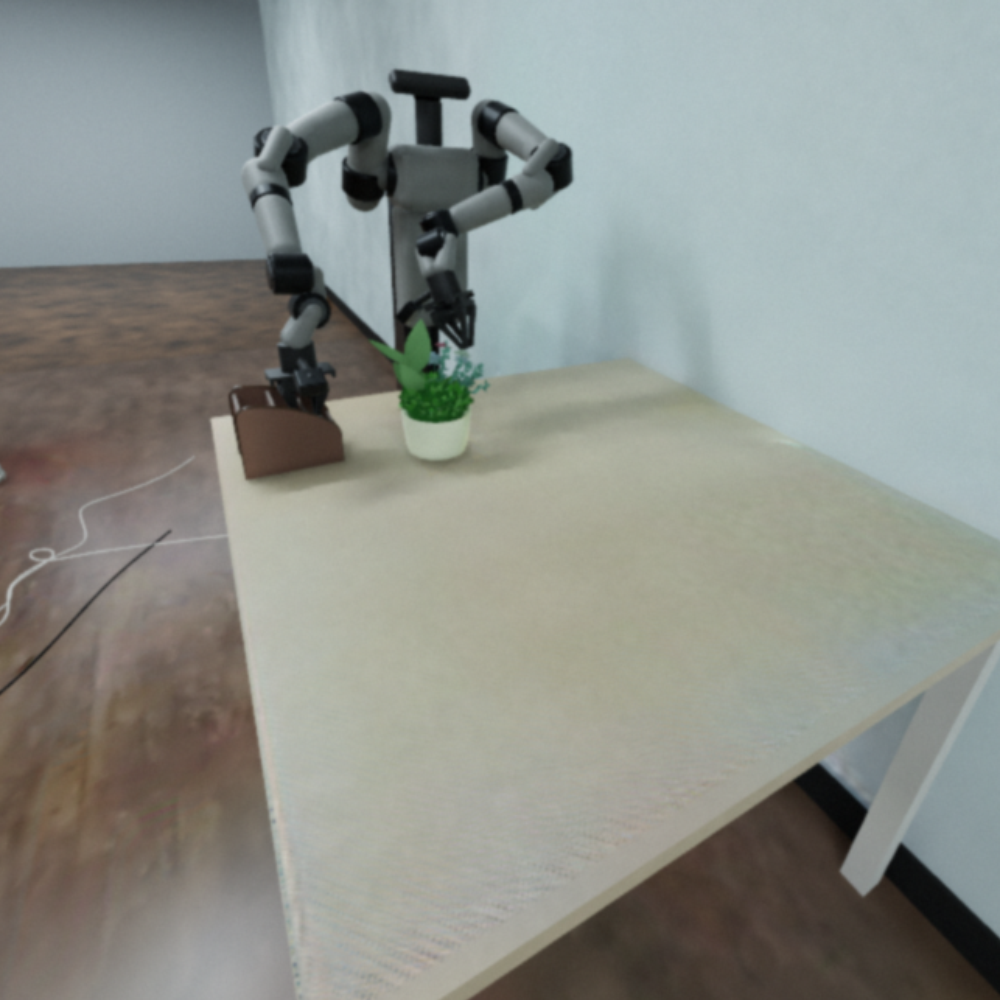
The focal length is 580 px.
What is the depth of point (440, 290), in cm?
106.4
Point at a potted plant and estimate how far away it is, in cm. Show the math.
Location: (423, 406)
Endpoints: (416, 325), (462, 452)
Span in pixels = sqrt((462 - 416)^2 + (452 - 325)^2) = 135 px
True span ≈ 23.5 cm
Depth = focal length * true span / span in pixels = 580 * 23.5 / 135 = 101.0 cm
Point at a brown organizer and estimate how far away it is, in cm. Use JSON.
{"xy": [268, 419], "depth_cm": 91.3}
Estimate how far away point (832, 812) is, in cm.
124.4
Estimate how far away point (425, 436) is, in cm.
99.0
